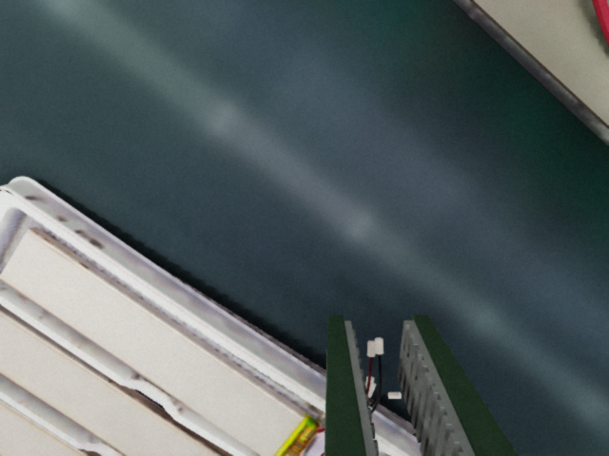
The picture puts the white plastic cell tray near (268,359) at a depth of 13 cm.
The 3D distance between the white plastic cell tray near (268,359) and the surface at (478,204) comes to 10 cm.
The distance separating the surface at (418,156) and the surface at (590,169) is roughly 6 cm.
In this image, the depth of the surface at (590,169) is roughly 14 cm.
